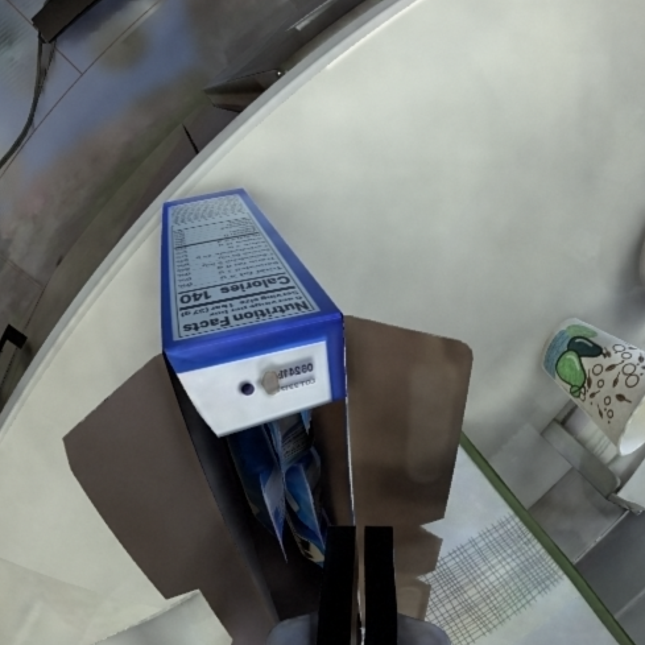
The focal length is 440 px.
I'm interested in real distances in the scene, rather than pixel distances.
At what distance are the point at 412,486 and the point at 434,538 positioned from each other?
0.102 feet

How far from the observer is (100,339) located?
0.741ft

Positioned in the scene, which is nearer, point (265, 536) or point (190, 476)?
point (190, 476)

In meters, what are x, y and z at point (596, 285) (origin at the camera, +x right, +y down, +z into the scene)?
(0.251, -0.035, 0.354)

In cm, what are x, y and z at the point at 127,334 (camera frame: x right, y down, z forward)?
(-10.8, 0.6, 23.0)

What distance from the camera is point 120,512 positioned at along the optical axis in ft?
0.283

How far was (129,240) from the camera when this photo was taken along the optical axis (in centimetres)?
21.4

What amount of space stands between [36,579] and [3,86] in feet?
3.223

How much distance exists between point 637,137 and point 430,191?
0.716ft

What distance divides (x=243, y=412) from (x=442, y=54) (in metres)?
0.219

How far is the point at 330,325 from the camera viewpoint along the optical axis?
0.100 m

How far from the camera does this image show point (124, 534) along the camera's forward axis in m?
0.088

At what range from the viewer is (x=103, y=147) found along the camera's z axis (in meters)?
0.888

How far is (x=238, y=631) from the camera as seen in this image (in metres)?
0.139

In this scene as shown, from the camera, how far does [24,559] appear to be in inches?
10.92

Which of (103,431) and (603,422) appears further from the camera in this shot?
(603,422)

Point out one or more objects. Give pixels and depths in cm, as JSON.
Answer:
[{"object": "wrapped bar", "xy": [301, 480], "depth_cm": 16.4}, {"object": "square napkin holder", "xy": [603, 482], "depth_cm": 36.0}]

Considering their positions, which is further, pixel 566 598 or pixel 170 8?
pixel 170 8
